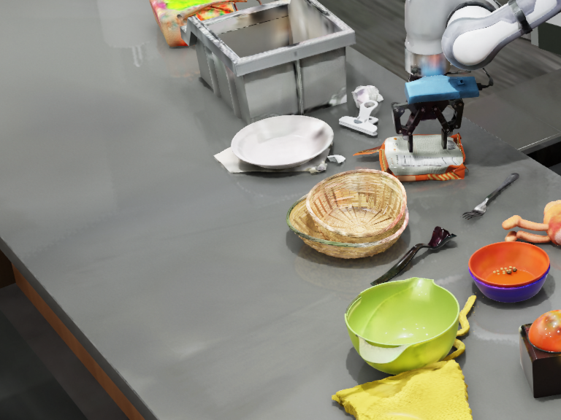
<question>Looking at this photo, what's the depth of the white plate seen at x=250, y=143?</question>
<answer>Depth: 3.43 metres.</answer>
<question>From this vantage point, how far off is the spot at x=489, y=269?</question>
<answer>2.93 metres from the camera.</answer>
<question>Give the depth of the spot at x=226, y=154 relative to the camera.</question>
<answer>Close to 3.43 metres.</answer>
<question>what depth is the grey plastic bin seen at x=283, y=78 at</question>
<answer>The camera is 3.49 metres from the grey plastic bin seen at x=283, y=78.</answer>
<question>need distance the spot at x=226, y=154 to the spot at x=491, y=275</question>
<answer>Best guess: 0.74 metres.</answer>
